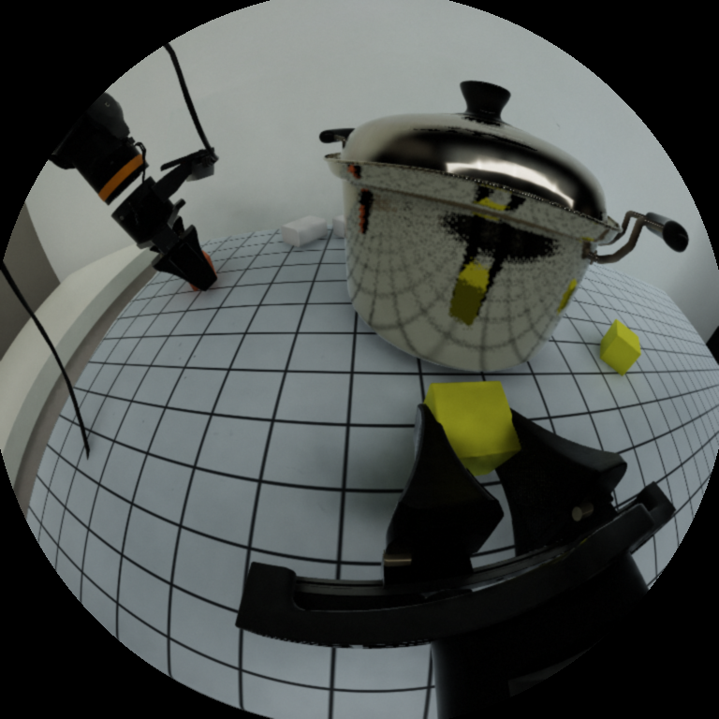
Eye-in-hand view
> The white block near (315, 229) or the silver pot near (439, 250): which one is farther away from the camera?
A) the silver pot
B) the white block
B)
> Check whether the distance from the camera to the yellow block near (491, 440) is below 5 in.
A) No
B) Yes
B)
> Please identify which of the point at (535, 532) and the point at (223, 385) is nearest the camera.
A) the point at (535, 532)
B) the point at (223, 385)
A)
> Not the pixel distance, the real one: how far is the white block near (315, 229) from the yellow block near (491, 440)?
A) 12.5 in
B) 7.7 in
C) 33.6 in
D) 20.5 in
A)
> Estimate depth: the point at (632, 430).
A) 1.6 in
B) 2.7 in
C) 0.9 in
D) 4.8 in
D)
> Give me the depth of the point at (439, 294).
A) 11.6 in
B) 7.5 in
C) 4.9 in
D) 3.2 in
C)
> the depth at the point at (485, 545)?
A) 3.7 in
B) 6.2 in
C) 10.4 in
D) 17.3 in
A)
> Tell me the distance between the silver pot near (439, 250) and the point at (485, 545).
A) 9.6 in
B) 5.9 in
B)
